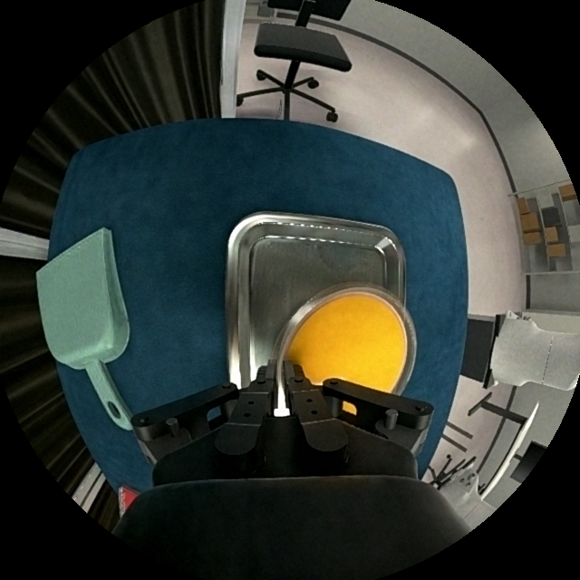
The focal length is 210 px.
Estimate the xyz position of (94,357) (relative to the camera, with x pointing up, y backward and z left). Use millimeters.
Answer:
(-68, -135, 195)

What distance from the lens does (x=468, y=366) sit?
13.35 inches

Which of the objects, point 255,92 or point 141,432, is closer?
point 141,432

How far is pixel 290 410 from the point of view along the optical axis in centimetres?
10.2

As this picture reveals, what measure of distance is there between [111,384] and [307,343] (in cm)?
20.7

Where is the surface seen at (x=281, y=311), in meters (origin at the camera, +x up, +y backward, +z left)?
(-0.019, -0.187, 0.008)

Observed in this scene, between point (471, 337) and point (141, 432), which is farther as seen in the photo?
point (471, 337)

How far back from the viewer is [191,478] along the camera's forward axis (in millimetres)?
36

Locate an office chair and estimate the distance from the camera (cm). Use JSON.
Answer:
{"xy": [323, 60], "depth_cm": 48.3}

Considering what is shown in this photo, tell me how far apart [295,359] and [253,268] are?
87 mm

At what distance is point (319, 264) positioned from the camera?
195mm

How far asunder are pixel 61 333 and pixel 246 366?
21.4 centimetres

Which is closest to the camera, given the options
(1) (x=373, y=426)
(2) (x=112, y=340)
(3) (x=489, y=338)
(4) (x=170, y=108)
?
(1) (x=373, y=426)

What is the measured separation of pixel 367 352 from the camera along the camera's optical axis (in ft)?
0.510

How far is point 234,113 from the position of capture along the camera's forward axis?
38.4cm

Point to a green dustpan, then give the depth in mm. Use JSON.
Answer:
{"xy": [73, 331], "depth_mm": 126}

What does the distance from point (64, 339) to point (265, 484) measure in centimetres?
25.7

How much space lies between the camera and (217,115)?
1.201 feet

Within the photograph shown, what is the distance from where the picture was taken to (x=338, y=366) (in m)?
0.150
